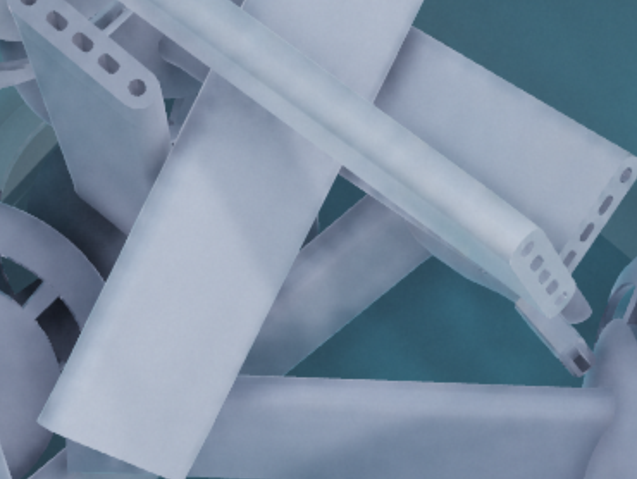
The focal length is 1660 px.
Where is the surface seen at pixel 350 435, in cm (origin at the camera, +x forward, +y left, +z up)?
(47.2, -0.9, -5.6)

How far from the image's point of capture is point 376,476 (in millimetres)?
488

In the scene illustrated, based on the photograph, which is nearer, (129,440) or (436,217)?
(436,217)

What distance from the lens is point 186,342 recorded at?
42.6cm

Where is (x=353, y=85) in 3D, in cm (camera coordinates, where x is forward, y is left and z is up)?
(43.5, -0.9, 4.0)

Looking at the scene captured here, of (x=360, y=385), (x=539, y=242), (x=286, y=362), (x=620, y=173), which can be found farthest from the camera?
(x=286, y=362)

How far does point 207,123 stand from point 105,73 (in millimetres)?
38

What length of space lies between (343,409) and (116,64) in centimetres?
12.5

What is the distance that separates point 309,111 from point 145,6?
0.062 meters

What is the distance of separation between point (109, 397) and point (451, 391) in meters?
0.102

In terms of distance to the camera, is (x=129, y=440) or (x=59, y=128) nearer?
(x=129, y=440)

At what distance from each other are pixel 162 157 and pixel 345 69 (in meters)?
0.052

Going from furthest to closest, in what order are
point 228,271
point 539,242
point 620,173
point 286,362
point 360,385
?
point 286,362 > point 360,385 > point 228,271 > point 620,173 > point 539,242

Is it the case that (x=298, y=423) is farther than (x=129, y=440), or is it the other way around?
(x=298, y=423)

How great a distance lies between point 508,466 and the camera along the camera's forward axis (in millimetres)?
484

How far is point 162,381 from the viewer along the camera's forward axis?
42.5 cm

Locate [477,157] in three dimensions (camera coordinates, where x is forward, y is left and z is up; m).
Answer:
(0.422, -0.040, 0.021)

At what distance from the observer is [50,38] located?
1.277ft

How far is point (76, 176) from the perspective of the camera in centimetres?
51.3

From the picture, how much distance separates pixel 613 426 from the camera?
1.530 feet

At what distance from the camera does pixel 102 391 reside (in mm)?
417

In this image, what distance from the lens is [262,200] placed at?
42.9 cm

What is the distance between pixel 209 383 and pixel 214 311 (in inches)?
0.76
